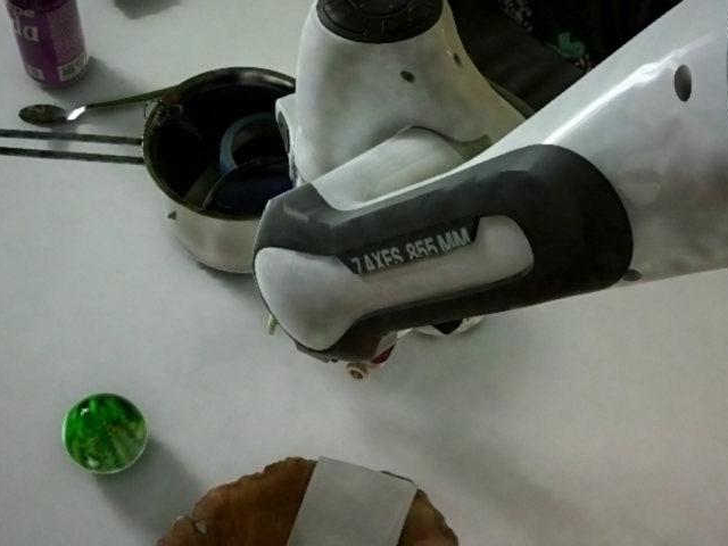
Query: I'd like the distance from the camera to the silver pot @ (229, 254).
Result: roughly 92.2 cm
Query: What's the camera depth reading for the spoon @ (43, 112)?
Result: roughly 103.2 cm
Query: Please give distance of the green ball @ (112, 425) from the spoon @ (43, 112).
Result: roughly 37.6 cm
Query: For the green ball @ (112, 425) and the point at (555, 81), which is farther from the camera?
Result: the point at (555, 81)
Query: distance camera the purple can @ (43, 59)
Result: roughly 101.9 cm
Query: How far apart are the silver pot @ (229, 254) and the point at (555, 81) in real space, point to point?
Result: roughly 65.7 cm
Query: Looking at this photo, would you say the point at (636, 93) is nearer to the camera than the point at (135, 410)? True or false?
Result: true
